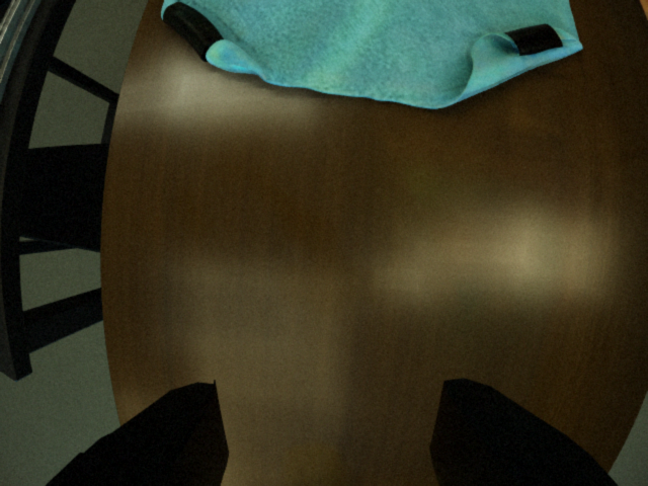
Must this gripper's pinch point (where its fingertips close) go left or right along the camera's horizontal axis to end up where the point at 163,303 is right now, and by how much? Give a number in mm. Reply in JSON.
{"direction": "left", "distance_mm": 88}

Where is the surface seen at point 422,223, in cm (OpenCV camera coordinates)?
(4.8, -1.0, 14.7)

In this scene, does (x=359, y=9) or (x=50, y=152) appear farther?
(x=50, y=152)

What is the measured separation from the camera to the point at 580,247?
146mm

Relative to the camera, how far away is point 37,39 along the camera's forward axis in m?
0.119

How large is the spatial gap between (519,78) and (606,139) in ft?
0.265

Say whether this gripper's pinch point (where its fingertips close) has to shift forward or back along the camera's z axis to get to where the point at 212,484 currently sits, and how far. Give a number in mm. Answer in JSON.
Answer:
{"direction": "back", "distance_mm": 18}

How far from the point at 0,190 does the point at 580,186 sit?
0.373 m

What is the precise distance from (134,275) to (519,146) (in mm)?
224

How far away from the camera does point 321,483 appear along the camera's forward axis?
6.17 inches

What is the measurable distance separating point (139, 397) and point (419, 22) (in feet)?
0.905

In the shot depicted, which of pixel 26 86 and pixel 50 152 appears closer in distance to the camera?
pixel 26 86

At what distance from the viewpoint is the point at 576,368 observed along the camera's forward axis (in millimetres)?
151

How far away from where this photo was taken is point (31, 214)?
15.37 inches

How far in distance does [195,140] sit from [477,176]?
14.6 cm

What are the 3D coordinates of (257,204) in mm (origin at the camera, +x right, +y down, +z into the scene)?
(-32, -19, 147)

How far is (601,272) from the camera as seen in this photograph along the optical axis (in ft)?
0.482

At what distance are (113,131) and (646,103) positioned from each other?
39.0 centimetres

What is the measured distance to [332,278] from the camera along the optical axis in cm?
14.9

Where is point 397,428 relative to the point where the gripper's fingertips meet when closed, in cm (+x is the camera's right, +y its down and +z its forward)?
(4.0, 6.1, 8.5)

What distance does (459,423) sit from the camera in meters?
0.052

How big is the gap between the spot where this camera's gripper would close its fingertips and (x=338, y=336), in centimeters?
8.2

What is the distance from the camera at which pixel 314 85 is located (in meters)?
0.137

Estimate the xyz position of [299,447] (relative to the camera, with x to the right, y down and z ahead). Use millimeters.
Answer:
(-14, 119, 155)
